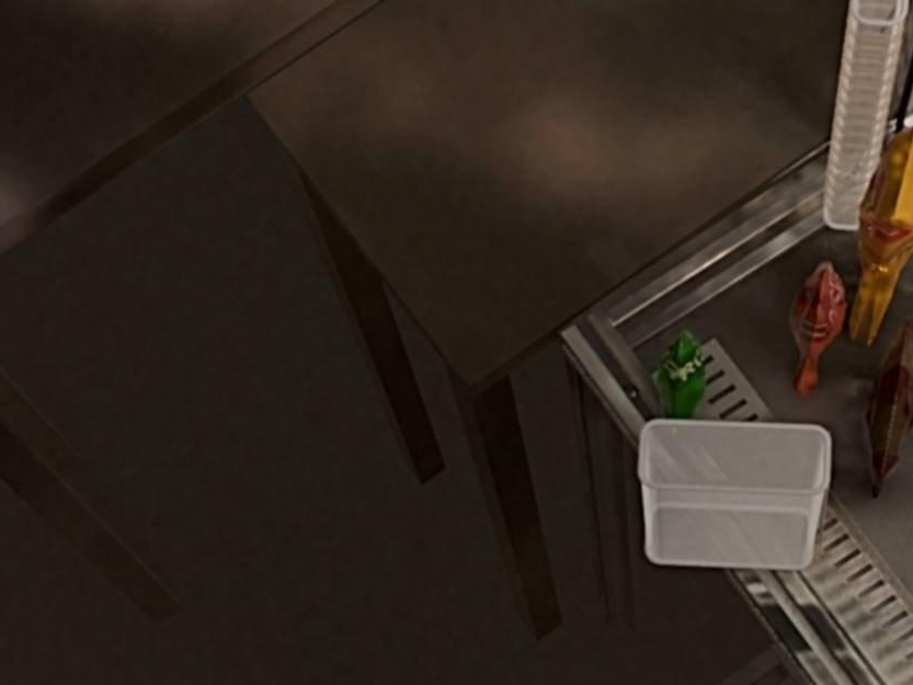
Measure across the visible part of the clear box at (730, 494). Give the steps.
Actual size ~ 9.6 cm
Opposite edges: (642, 491), (827, 498)
Size in pixels = sqrt((827 - 642)**2 + (498 - 491)**2) = 185 px
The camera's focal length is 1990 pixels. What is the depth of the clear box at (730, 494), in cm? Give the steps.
Distance = focal length * actual size / size in pixels = 1990 * 9.6 / 185 = 103.3 cm
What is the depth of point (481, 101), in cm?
125.7
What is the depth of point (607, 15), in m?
1.265
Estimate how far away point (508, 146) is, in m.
1.247
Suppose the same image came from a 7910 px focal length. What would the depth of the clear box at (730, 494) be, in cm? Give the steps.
Distance = focal length * actual size / size in pixels = 7910 * 9.6 / 185 = 410.5 cm
